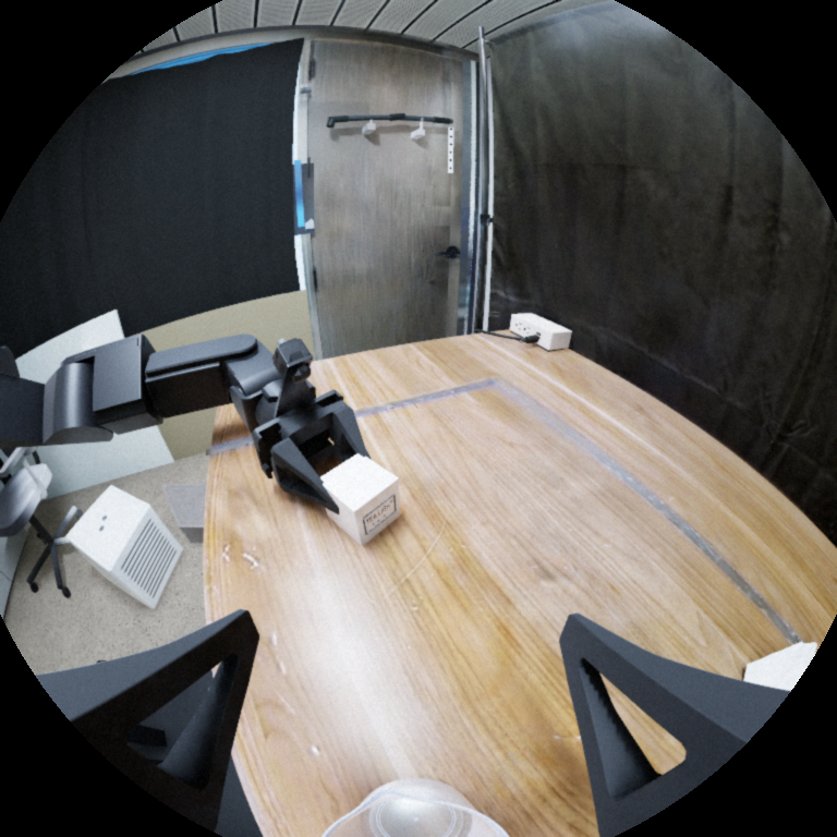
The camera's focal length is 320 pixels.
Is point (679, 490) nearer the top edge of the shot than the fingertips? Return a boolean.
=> true
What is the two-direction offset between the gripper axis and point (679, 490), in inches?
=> right 13.2in, then down 2.9in
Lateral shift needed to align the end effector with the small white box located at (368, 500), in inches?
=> left 1.4in
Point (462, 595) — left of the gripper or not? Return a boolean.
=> false
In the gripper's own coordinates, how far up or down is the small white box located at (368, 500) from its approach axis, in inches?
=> down 1.4in
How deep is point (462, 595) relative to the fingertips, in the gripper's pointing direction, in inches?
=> approx. 5.1in
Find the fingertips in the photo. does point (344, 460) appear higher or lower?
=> higher
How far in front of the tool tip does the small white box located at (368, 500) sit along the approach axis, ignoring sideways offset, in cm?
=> approx. 16.6cm
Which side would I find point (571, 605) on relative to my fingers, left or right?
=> right
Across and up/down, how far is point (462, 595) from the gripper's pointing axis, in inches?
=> right 1.5in, then down 4.2in
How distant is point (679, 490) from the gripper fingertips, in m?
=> approx. 0.404m
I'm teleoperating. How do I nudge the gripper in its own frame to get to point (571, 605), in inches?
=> right 5.1in, then down 4.5in, then forward 4.4in
